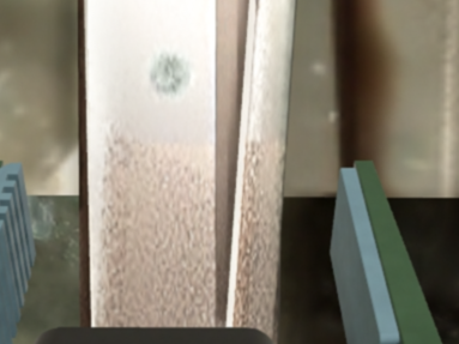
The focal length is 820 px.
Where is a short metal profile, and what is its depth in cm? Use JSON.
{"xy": [131, 20], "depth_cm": 18.1}
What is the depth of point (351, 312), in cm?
14.9
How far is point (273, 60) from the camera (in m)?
0.19
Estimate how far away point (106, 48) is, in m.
0.18
